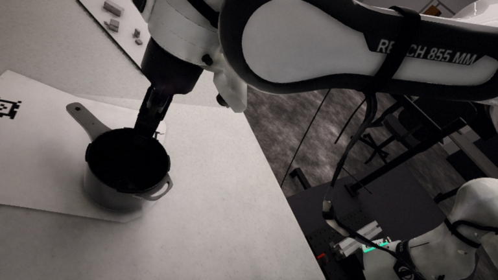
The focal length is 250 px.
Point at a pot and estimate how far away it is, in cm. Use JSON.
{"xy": [120, 188], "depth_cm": 41.7}
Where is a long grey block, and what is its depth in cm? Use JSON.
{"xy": [107, 5], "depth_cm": 67.5}
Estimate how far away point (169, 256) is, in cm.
39.8
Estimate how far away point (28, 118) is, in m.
0.41
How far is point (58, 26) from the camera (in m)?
0.57
